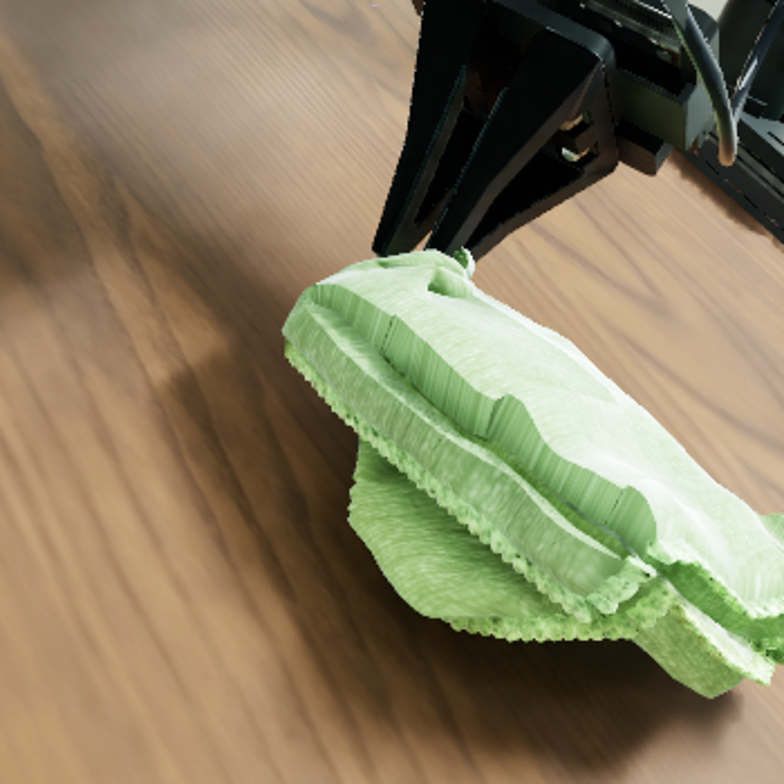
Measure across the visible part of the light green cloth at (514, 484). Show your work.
True size ≈ 15.6 cm
Edges: (289, 315), (770, 678)
Size in pixels = sqrt((770 - 289)^2 + (678 - 315)^2) = 603 px
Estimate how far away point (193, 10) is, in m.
0.59
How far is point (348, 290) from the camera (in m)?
0.35
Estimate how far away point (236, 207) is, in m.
0.47
